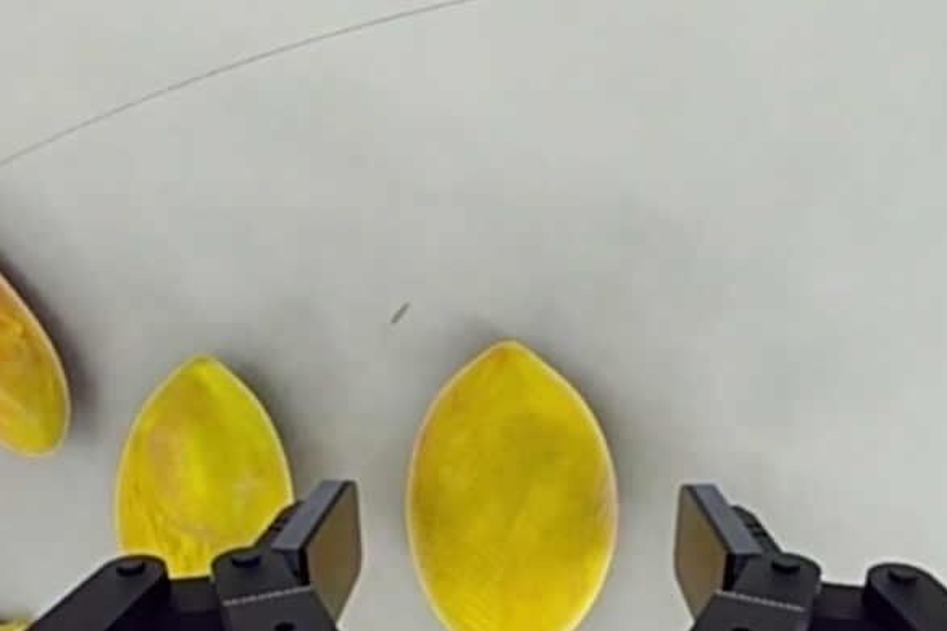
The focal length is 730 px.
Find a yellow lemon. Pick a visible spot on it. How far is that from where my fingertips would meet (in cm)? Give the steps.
Where the fingertips would meet: pixel (517, 525), depth ≈ 15.2 cm
Yellow lemon: pixel (473, 502), depth ≈ 14.6 cm
Ahead = object depth - fingertip depth = 14.6 - 15.2 = -0.6 cm
Right of the fingertips ≈ -0.9 cm
Down from the fingertips ≈ -0.6 cm
Straight-line distance = √(ahead² + right² + down²) = √((-0.6)² + (-0.9)² + (-0.6)²) = 1.2 cm
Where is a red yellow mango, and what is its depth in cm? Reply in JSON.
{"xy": [15, 401], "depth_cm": 18.6}
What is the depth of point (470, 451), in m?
0.148
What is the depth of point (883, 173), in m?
0.165
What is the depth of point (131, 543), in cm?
16.5
